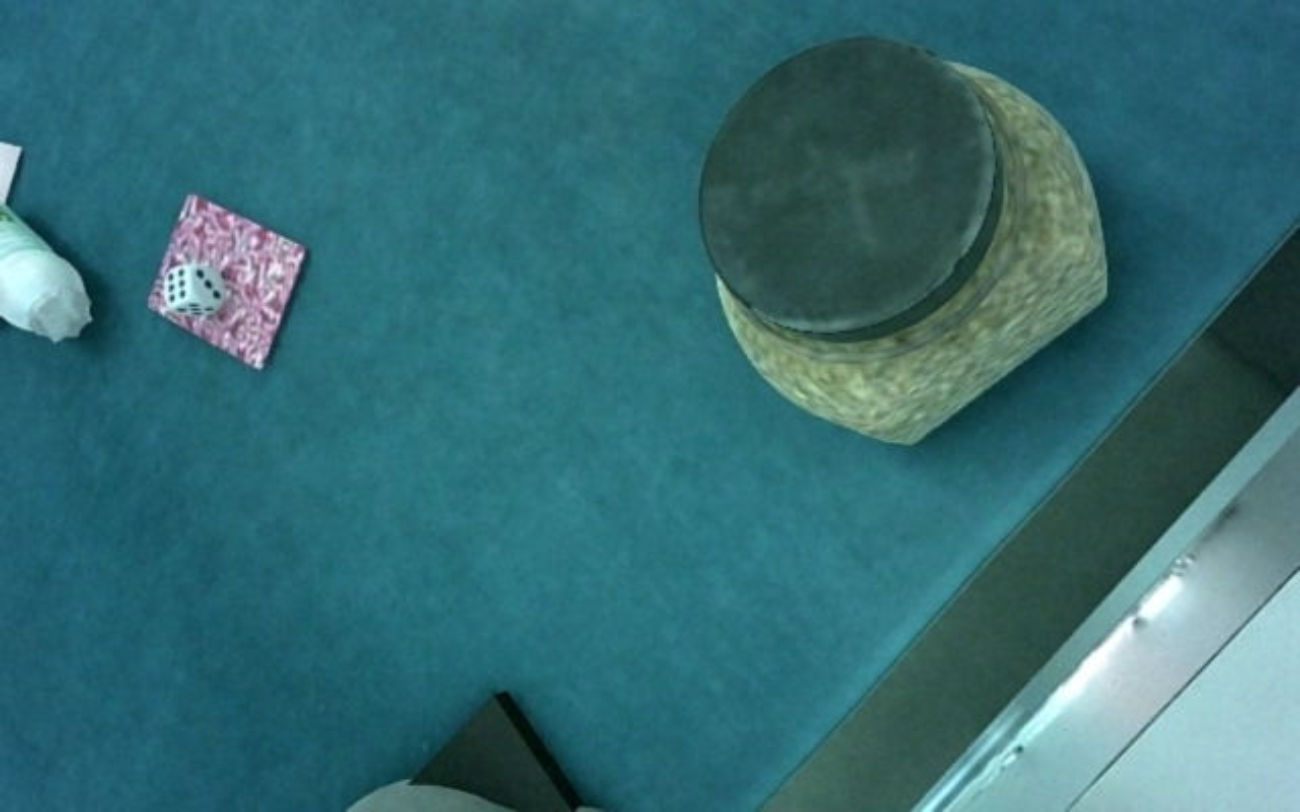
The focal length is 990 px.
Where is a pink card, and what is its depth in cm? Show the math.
Pixel: (244, 260)
Endpoints: (199, 336), (252, 223)
Span in the image = sqrt((252 - 199)^2 + (336 - 223)^2) = 125 px
True span ≈ 5.6 cm
Depth = focal length * true span / span in the image = 990 * 5.6 / 125 = 44.4 cm
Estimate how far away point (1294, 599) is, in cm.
69.3
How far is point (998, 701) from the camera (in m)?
0.941
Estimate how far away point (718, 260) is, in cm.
21.7
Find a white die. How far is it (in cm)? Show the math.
Pixel: (179, 289)
Endpoints: (195, 263), (195, 316)
Span in the image = 316 - 263 = 53 px
True span ≈ 2.3 cm
Depth = focal length * true span / span in the image = 990 * 2.3 / 53 = 43.0 cm
